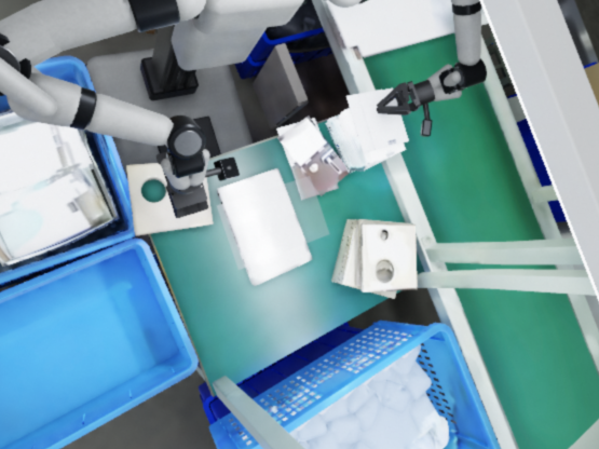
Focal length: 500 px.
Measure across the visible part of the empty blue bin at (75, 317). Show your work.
Real span ≈ 33.1 cm
Opposite edges: (1, 291), (72, 442)
Apparent span = √((72 − 1)² + (442 − 291)²) = 167 px
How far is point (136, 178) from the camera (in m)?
1.13
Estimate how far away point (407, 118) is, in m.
1.51
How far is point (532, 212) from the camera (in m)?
1.68
